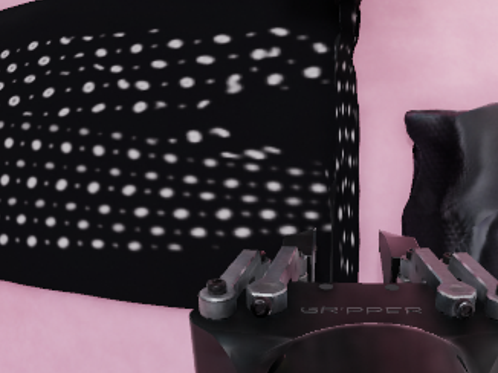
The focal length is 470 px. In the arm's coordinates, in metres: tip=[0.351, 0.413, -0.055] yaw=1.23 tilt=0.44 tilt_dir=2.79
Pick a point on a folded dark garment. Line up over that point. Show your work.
Folded dark garment: pixel (474, 164)
Where the gripper would land: (346, 236)
Gap right in the picture ≈ 0.067 m
Gap up in the picture ≈ 0.036 m
Picture right, in the arm's axes = (cos(yaw), sin(yaw)) = (cos(1.23), sin(1.23)) = (0.334, 0.942)
Picture up, in the arm's axes = (-sin(yaw), cos(yaw)) = (-0.942, 0.334)
Move = gap right * picture right + gap up * picture up = 0.067 * (0.334, 0.942) + 0.036 * (-0.942, 0.334) = (-0.012, 0.075) m
New position = tip + move = (0.351, 0.413) + (-0.012, 0.075) = (0.339, 0.488) m
Distance to move = sqrt((-0.012)^2 + 0.075^2) = 0.076 m
Lined up already (within 0.02 m)? 0.076 >= 0.02, so no
